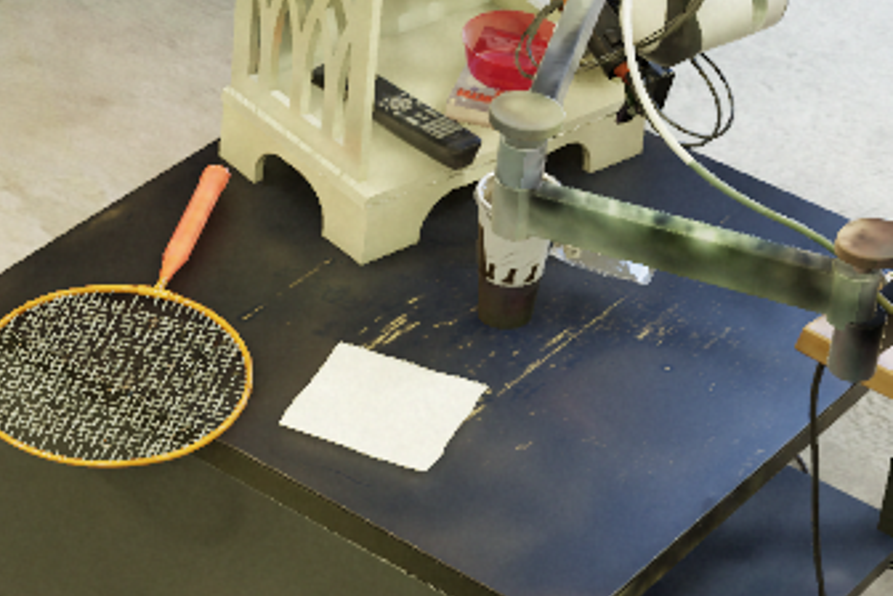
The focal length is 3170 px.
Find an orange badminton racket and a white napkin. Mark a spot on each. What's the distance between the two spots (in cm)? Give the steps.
Orange badminton racket: pixel (203, 206), depth ≈ 350.9 cm
White napkin: pixel (376, 413), depth ≈ 325.4 cm
Difference in the image plane ≈ 28.1 cm
Depth difference = 350.9 − 325.4 = 25.5 cm
Straight-line distance = √(difference in the image plane² + depth difference²) = √(28.1² + 25.5²) = 37.9 cm
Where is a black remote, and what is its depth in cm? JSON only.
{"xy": [413, 123], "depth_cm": 349.9}
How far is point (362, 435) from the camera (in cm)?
322.1
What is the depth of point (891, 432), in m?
3.914
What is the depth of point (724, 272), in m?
2.048
